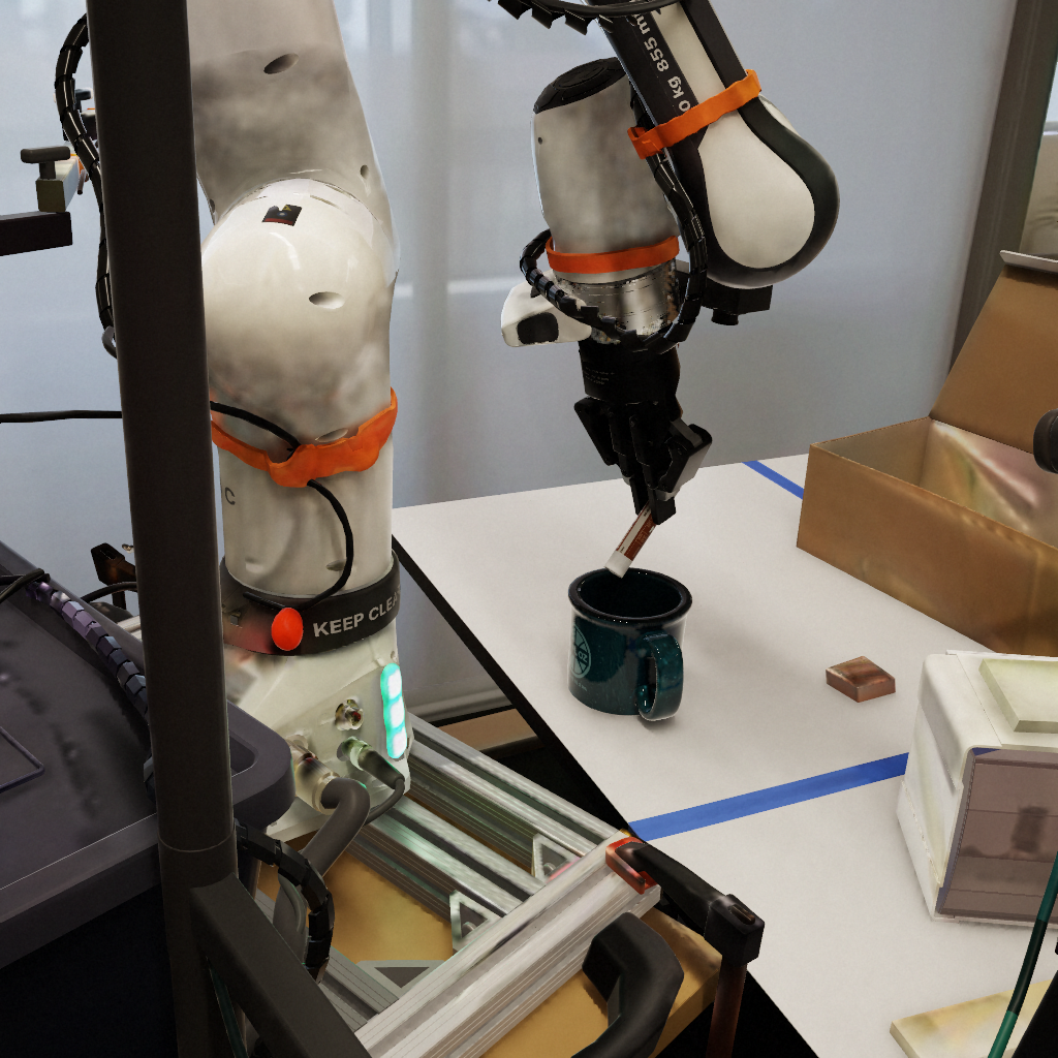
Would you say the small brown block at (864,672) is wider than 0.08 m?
no
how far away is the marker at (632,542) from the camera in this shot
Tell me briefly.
Its depth is about 0.997 m.
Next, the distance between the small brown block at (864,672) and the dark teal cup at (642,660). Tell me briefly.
Around 0.217 m, point to point.
